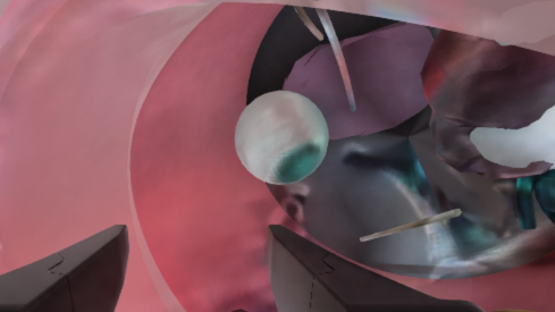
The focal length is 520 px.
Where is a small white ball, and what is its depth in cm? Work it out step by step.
Pixel: (274, 132)
Edge pixels: (248, 104), (314, 170)
Apparent size = sqrt((314 - 248)^2 + (170 - 104)^2) = 93 px
Physical size ≈ 4.0 cm
Distance = focal length * physical size / apparent size = 520 * 4.0 / 93 = 22.4 cm
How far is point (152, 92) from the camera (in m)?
0.191
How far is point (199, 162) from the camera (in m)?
0.245
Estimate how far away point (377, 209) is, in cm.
26.0
